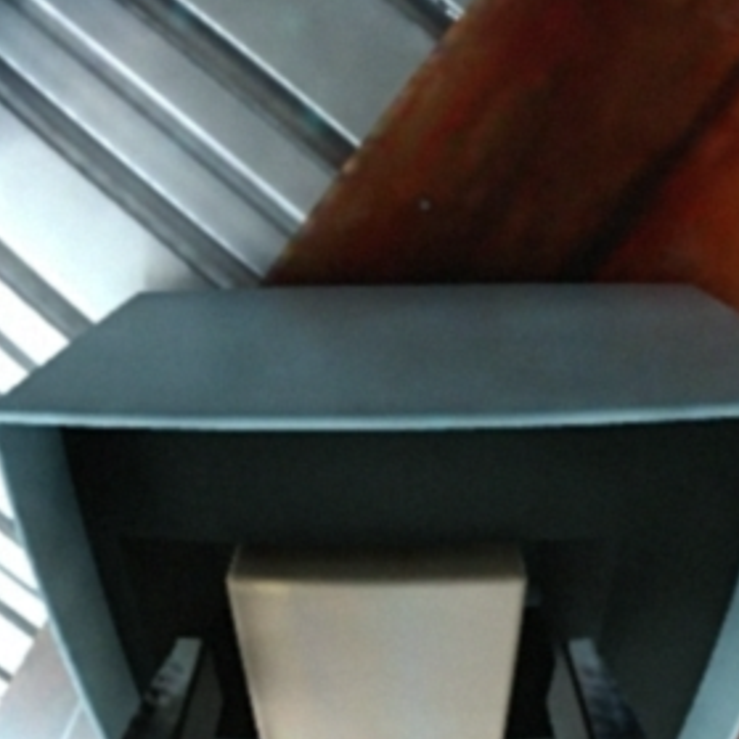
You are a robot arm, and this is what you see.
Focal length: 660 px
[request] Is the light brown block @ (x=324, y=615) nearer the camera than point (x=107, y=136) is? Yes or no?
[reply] Yes
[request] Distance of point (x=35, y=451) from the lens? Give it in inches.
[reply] 4.2
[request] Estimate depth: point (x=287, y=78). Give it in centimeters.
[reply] 14.3
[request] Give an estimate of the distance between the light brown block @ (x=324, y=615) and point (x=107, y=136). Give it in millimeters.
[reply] 123
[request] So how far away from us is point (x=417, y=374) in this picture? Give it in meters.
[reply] 0.104
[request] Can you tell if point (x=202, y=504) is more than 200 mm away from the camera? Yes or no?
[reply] No
